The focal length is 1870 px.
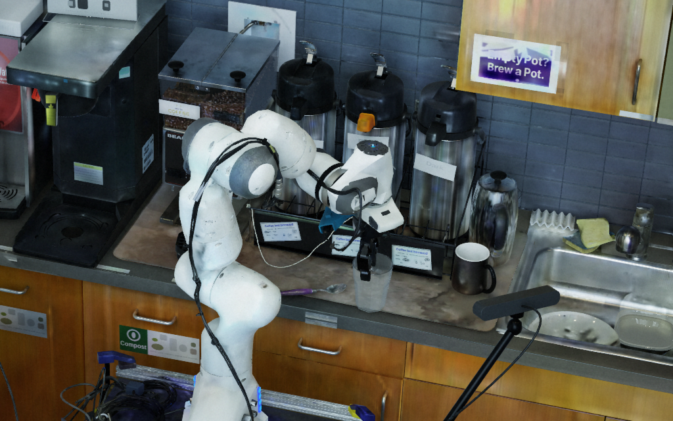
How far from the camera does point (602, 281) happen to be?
4612 millimetres

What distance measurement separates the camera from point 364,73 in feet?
14.738

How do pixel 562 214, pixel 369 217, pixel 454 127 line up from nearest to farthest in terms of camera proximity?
1. pixel 369 217
2. pixel 454 127
3. pixel 562 214

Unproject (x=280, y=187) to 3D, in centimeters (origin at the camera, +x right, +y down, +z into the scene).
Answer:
(-11.2, -4.5, 372.5)

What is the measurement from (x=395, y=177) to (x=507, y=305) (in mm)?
1111

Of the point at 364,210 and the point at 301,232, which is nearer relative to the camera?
the point at 364,210

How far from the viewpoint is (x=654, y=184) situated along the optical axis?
462.9cm

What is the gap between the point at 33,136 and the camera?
4581 millimetres

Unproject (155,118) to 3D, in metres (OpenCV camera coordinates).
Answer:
(-0.451, -0.230, 4.658)

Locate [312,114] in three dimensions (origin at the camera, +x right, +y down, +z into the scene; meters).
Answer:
(-0.058, -0.231, 4.495)

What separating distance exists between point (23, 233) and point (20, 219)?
8.7cm

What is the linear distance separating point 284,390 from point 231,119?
666mm

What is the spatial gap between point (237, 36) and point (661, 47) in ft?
3.470

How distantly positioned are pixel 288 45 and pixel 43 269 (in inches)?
32.69

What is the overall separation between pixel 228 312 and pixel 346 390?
0.678m

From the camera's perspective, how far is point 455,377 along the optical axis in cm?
434.4

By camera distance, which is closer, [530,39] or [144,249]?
[530,39]

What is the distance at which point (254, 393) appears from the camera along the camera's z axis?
4.018m

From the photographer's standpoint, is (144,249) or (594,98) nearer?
(594,98)

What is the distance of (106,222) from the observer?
4589 mm

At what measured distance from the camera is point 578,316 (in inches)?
178.06

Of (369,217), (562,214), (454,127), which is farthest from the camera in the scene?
(562,214)

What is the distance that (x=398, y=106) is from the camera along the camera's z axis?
4.458m
